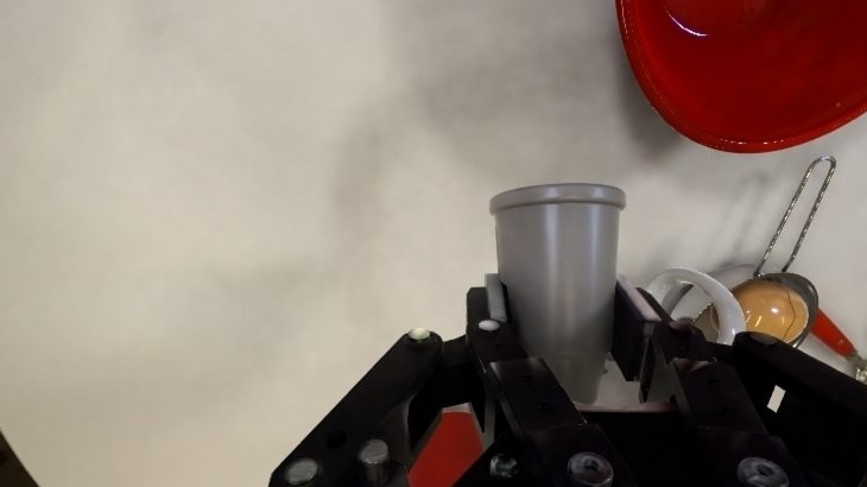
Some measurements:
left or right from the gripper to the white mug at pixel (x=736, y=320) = right
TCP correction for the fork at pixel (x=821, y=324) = 0.235 metres right and 0.092 metres down
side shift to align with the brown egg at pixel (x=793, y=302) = 0.174 metres right
